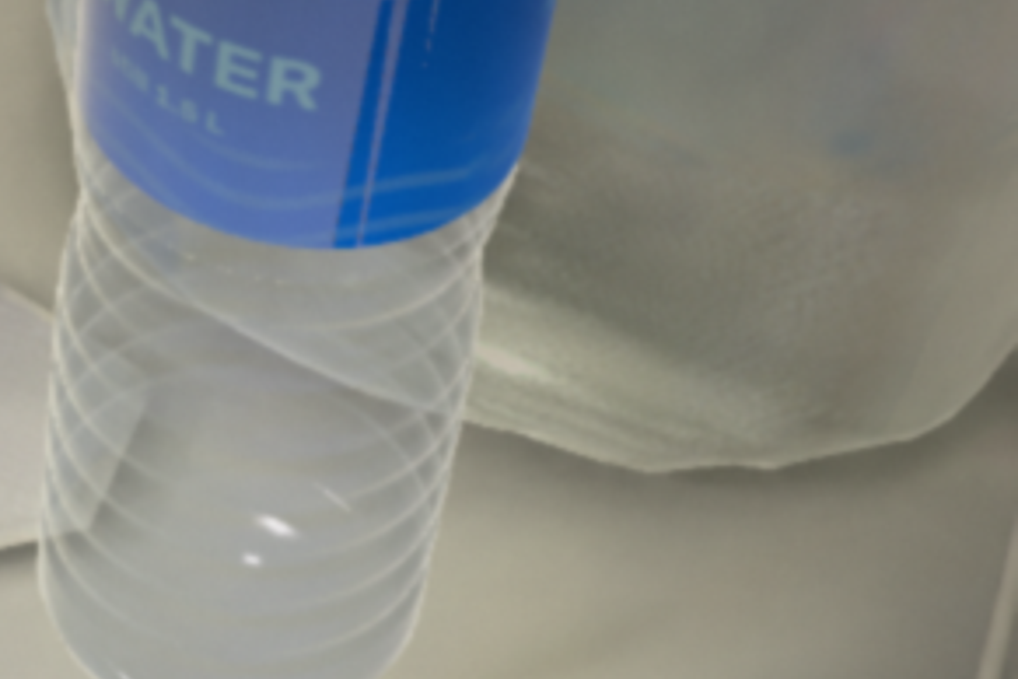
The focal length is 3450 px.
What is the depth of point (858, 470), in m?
0.827
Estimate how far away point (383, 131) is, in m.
0.617
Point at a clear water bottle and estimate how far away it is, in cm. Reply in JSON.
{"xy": [257, 547], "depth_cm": 70.3}
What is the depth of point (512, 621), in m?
0.788
